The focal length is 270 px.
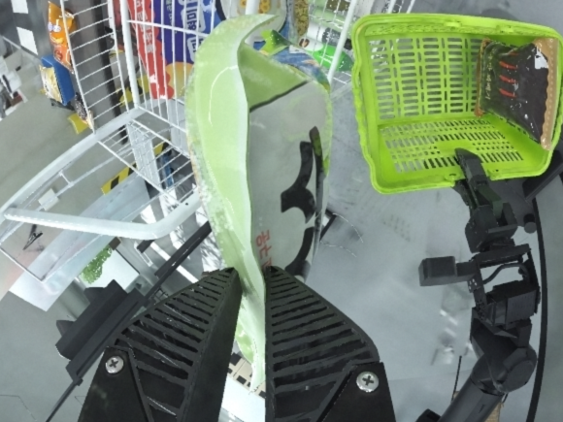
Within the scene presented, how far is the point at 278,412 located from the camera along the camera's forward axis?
42mm

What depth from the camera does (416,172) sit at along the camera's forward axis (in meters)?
0.389

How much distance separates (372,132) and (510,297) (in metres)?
0.287

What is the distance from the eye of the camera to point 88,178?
4.976 ft

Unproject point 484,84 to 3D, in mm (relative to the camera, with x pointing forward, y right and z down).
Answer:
(341, 353, -230)

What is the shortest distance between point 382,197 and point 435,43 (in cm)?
105.6

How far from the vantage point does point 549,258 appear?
372mm

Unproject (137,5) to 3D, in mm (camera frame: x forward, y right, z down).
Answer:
(277, -212, -310)

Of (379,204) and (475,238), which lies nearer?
(475,238)

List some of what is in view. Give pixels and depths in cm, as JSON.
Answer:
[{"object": "snack bag", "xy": [522, 91], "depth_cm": 26.2}, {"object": "green basket", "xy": [363, 67], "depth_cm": 29.0}, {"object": "snack rack", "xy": [80, 223], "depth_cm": 27.9}]

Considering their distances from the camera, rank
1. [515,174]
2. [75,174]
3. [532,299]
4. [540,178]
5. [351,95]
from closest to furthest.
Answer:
1. [532,299]
2. [515,174]
3. [540,178]
4. [351,95]
5. [75,174]

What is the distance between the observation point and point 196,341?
0.184ft

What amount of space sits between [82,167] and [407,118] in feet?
5.962

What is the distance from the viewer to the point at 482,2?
53.8 centimetres

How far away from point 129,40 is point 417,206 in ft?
4.462

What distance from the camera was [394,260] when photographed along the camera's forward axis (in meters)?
1.615

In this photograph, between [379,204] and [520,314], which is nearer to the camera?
[520,314]

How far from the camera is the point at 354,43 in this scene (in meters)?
0.267
